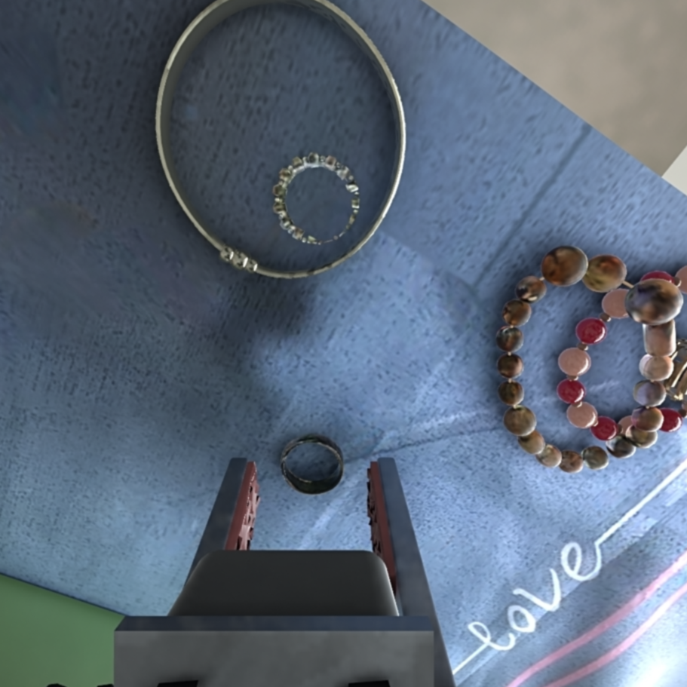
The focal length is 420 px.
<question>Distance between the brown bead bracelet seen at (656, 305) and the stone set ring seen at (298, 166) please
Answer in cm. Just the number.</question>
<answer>9.4</answer>
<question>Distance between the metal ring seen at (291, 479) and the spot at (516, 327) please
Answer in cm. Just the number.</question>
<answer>8.6</answer>
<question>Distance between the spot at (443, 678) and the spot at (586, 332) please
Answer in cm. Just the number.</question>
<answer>9.2</answer>
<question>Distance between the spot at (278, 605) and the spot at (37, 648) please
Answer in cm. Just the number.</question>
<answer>17.4</answer>
